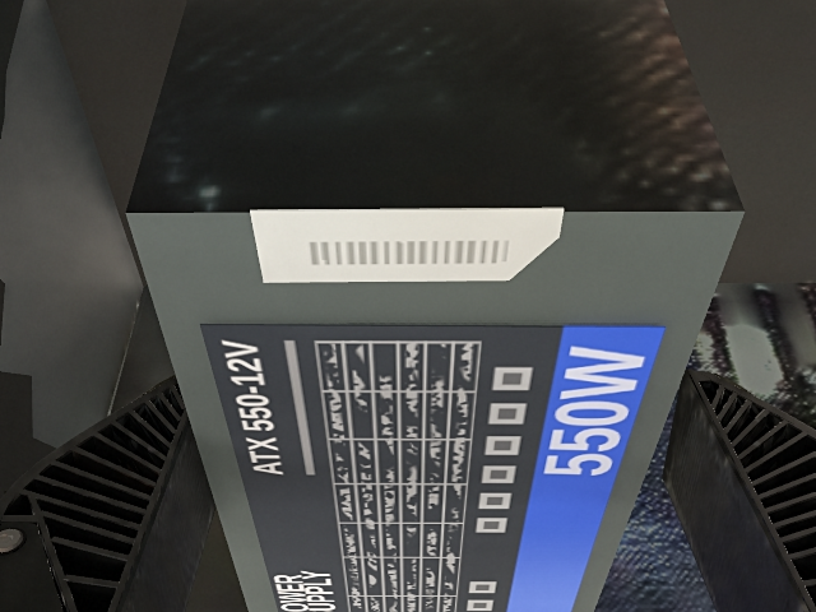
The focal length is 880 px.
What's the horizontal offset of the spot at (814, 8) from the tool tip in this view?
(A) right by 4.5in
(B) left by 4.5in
A
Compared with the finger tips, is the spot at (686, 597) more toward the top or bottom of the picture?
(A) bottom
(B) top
A
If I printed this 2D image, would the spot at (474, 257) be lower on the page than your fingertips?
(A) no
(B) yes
A
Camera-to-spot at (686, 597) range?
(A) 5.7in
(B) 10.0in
B
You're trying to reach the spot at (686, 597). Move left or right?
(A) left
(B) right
B
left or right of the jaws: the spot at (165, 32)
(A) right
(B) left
B
